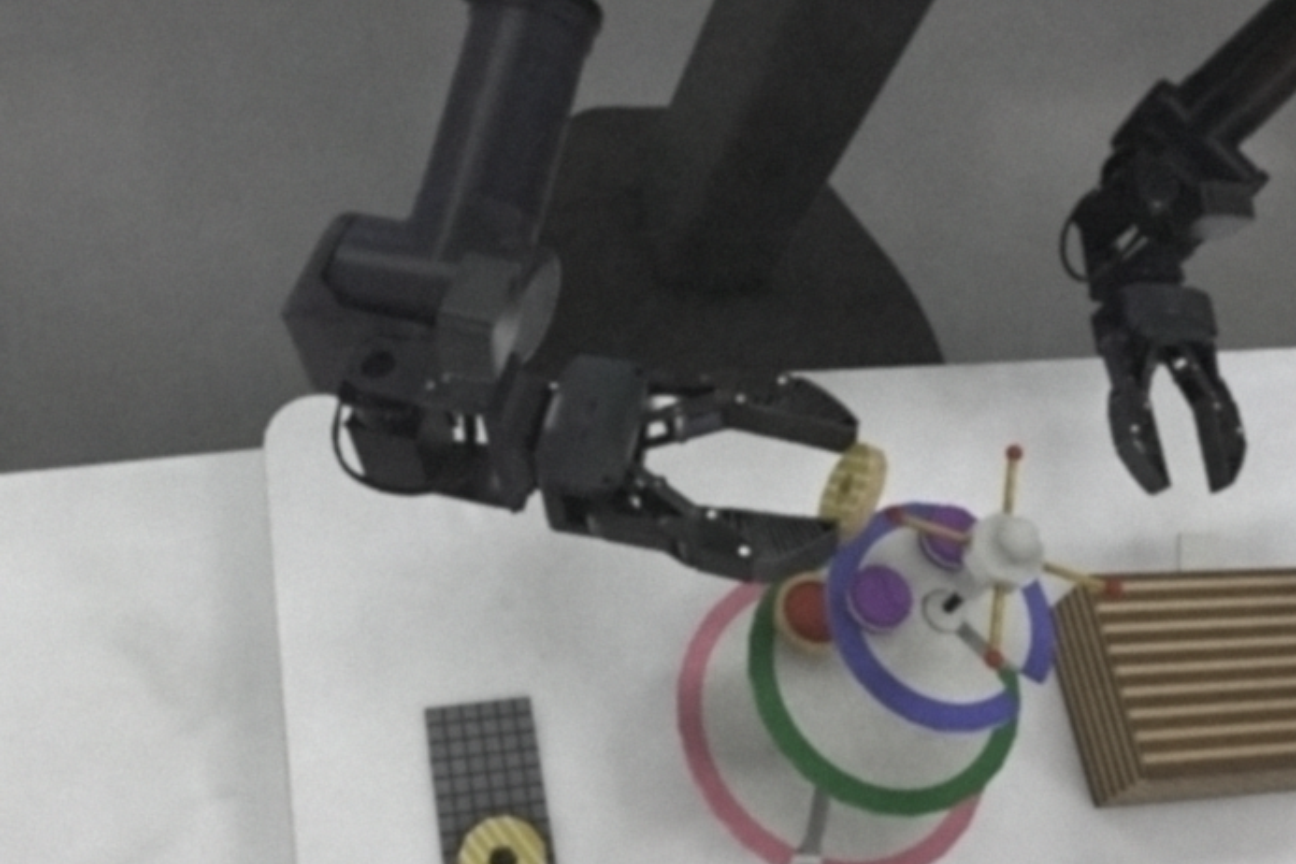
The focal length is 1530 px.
A gripper closing on the macaron at pixel [883, 597] needs an opening of about 3.6 centimeters.
From the striped box at pixel [1259, 683] to the cooling rack at pixel [468, 743] it is 57.4 centimeters.
Depth-wise, of the stand at pixel [1014, 552] and the cooling rack, the nearer is the stand.
